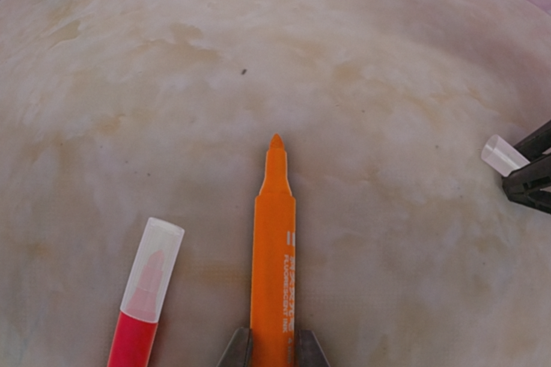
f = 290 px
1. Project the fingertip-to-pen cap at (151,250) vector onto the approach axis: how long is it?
1.5 cm
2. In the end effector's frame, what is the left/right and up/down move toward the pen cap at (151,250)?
left: 4.3 cm, then up: 2.8 cm
